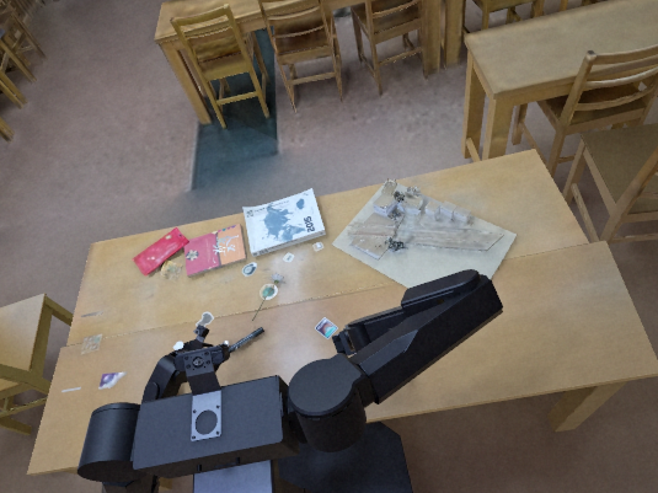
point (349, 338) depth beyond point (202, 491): 23.0 cm
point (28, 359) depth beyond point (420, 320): 101.3 cm
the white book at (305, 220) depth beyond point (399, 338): 80.2 cm
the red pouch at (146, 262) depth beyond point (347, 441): 92.0 cm
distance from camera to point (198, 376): 78.3 cm
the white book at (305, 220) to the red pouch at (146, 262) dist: 63.0 cm
